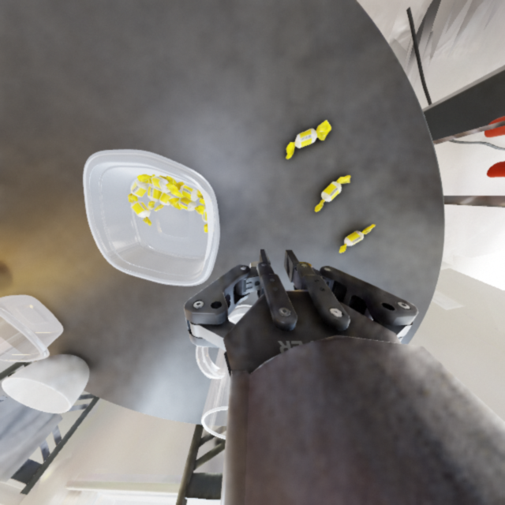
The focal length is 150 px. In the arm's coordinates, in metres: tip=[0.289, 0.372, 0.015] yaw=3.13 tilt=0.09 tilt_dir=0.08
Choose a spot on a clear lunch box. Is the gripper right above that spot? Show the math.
Clear lunch box: pixel (187, 249)
Spot straight below the gripper: (271, 236)
Error right in the image ≈ -0.149 m
Error up in the image ≈ -0.031 m
Image right, in the arm's axes = (cos(yaw), sin(yaw)) = (cos(3.13), sin(3.13)) = (-1.000, 0.012)
Image up, in the arm's axes = (-sin(yaw), cos(yaw)) = (-0.012, -1.000)
Move = error right × image right + error up × image up = -0.149 × (-1.000, 0.012) + (-0.031) × (-0.012, -1.000) = (0.149, 0.029) m
New position = tip + move = (0.289, 0.372) + (0.149, 0.029) = (0.438, 0.401) m
Length of the move = √(0.149² + 0.029²) = 0.152 m
Lined up (within 0.02 m)? 0.152 ≥ 0.02, so no
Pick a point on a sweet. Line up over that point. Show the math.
Sweet: pixel (312, 135)
Spot straight below the gripper: (271, 236)
Error right in the image ≈ 0.038 m
Error up in the image ≈ 0.134 m
Image right, in the arm's axes = (cos(yaw), sin(yaw)) = (cos(3.13), sin(3.13)) = (-1.000, 0.012)
Image up, in the arm's axes = (-sin(yaw), cos(yaw)) = (-0.012, -1.000)
Move = error right × image right + error up × image up = 0.038 × (-1.000, 0.012) + 0.134 × (-0.012, -1.000) = (-0.040, -0.134) m
New position = tip + move = (0.289, 0.372) + (-0.040, -0.134) = (0.249, 0.238) m
Length of the move = √((-0.040)² + (-0.134)²) = 0.140 m
Lined up before moving (within 0.02 m)? 0.140 ≥ 0.02, so no
